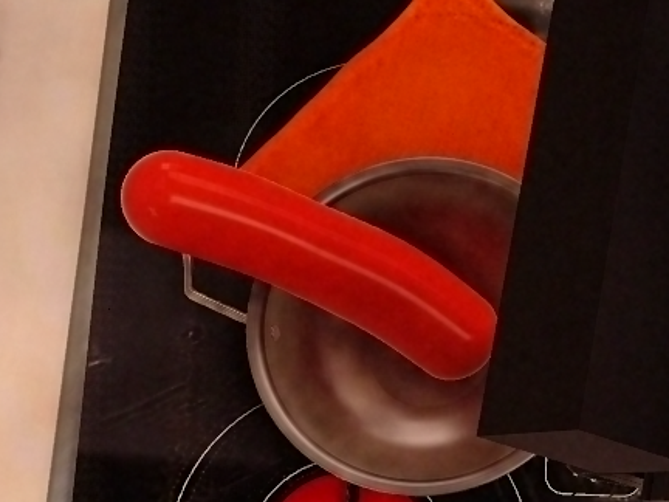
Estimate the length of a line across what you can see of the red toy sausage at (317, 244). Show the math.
Actual span: about 2.6 cm
Edge pixels: (294, 295), (335, 209)
Span in pixels = sqrt((335 - 294)^2 + (295 - 209)^2) = 95 px
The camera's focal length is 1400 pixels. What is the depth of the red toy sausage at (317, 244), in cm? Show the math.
Depth = focal length * actual span / span in pixels = 1400 * 2.6 / 95 = 38.3 cm
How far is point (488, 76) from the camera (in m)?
0.437
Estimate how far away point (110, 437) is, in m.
0.422
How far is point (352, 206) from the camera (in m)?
0.410
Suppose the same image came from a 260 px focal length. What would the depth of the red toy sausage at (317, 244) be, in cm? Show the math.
Depth = focal length * actual span / span in pixels = 260 * 2.6 / 95 = 7.1 cm
